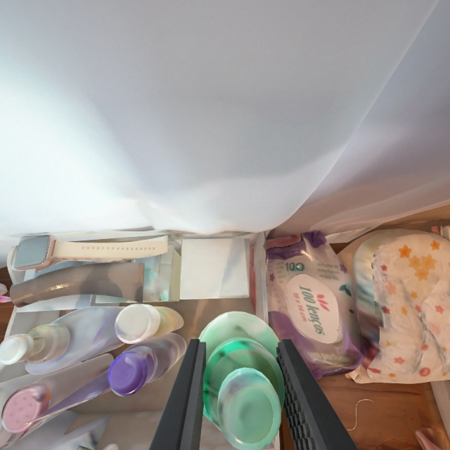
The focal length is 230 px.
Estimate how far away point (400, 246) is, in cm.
32.1
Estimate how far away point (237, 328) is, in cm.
11.7
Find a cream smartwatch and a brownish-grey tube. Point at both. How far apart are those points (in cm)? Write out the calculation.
Cream smartwatch: pixel (28, 255), depth ≈ 25.8 cm
Brownish-grey tube: pixel (61, 283), depth ≈ 26.6 cm
Offset in the image plane ≈ 4.6 cm
Depth offset = 26.6 − 25.8 = 0.8 cm
Distance = √(offset in the image plane² + depth offset²) = √(4.6² + 0.8²) = 4.7 cm
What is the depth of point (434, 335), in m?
0.305
